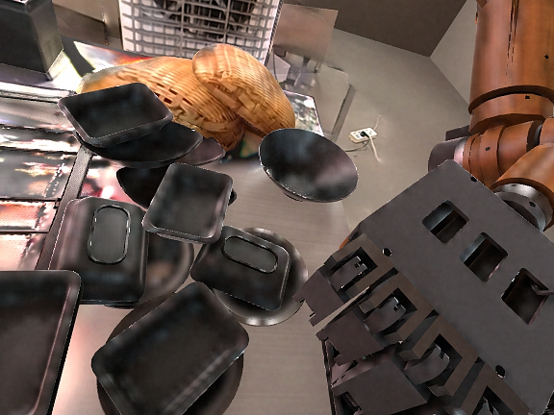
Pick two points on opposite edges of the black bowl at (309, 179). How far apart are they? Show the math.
Actual size ≈ 13.5 cm
Opposite edges: (259, 160), (357, 172)
Size in pixels = sqrt((357 - 259)^2 + (172 - 160)^2) = 99 px
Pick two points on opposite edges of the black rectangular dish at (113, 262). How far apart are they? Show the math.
Actual size ≈ 8.4 cm
Opposite edges: (95, 300), (102, 197)
Size in pixels = sqrt((102 - 95)^2 + (300 - 197)^2) = 103 px
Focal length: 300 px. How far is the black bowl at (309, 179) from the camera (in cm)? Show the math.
Depth = focal length * actual size / size in pixels = 300 * 13.5 / 99 = 40.9 cm
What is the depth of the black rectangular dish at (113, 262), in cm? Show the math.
Depth = focal length * actual size / size in pixels = 300 * 8.4 / 103 = 24.5 cm
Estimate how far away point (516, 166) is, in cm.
26.0
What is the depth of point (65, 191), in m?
0.279
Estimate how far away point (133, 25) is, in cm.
91.1
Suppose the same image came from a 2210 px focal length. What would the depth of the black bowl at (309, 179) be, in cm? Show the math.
Depth = focal length * actual size / size in pixels = 2210 * 13.5 / 99 = 301.4 cm
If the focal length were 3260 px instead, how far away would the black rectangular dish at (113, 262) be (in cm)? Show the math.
Depth = focal length * actual size / size in pixels = 3260 * 8.4 / 103 = 265.9 cm
